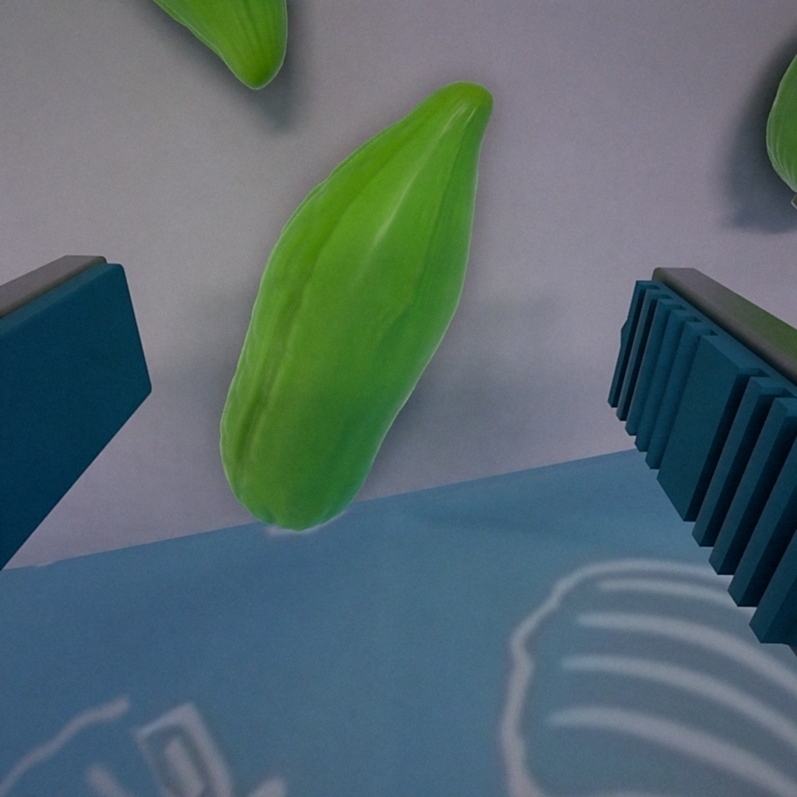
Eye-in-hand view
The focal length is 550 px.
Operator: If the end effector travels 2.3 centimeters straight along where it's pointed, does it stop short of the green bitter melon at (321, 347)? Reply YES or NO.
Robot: YES
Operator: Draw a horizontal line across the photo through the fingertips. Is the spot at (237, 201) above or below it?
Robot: above
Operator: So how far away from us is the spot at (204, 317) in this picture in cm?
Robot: approx. 17.6 centimeters
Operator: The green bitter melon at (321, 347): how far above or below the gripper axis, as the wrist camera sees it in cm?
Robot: 1.9 centimeters down
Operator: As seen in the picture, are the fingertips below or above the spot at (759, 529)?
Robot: above
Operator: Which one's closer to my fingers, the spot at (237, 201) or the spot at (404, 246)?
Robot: the spot at (404, 246)
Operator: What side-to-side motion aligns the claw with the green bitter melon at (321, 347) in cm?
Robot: 1.5 centimeters left
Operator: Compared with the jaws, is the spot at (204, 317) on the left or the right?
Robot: left
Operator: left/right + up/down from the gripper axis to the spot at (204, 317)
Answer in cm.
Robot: 6.1 centimeters left and 3.1 centimeters down
